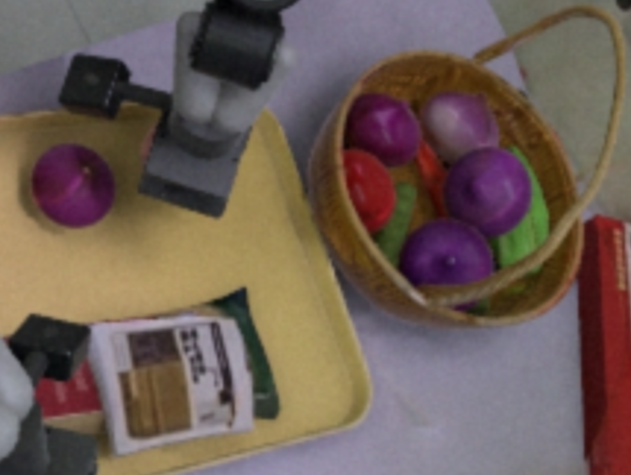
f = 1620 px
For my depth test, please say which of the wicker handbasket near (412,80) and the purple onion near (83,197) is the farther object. wicker handbasket
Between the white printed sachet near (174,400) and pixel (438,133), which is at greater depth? pixel (438,133)
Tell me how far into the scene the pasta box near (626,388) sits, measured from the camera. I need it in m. 1.49
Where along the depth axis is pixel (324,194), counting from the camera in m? 1.37
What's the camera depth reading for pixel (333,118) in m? 1.39
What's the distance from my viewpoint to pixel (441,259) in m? 1.38
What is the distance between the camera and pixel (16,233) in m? 1.27
